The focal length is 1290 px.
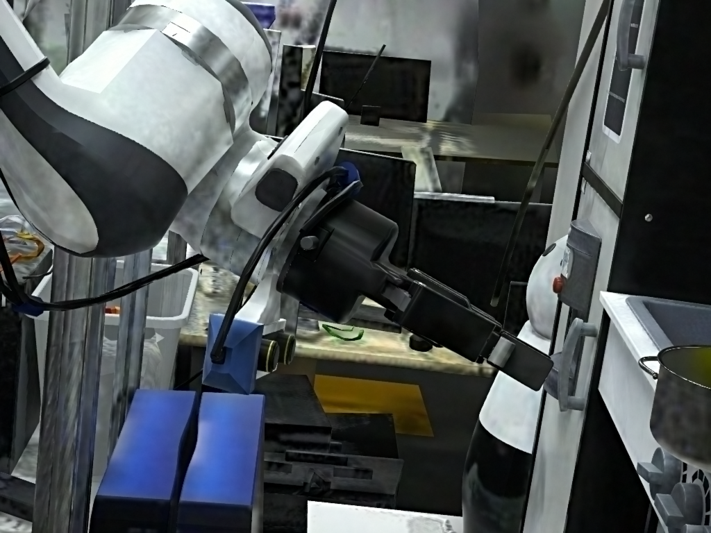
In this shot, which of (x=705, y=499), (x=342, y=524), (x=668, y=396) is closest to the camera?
(x=668, y=396)

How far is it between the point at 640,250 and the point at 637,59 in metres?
0.184

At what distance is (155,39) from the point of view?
0.721m

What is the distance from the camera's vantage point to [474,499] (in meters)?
1.735

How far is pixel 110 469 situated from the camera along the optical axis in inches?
64.97

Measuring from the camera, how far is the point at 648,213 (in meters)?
1.242

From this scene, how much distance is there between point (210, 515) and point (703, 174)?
2.388 feet

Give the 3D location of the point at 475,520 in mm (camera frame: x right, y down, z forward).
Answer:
(162, 342, 1737)

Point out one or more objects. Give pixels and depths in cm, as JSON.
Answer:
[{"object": "hob knob", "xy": [681, 504], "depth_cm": 86.9}]

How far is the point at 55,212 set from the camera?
69.5 cm

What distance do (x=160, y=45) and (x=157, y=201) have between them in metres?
0.091

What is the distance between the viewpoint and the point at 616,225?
127.6cm

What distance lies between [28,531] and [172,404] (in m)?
0.363

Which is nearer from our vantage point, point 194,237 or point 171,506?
point 194,237

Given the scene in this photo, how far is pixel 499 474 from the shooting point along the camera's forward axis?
1.694 m

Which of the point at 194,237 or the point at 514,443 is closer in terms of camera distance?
the point at 194,237

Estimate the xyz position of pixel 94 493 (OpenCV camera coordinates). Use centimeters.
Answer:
(-44.7, 38.7, 221.0)

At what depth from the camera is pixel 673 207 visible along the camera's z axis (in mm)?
1240
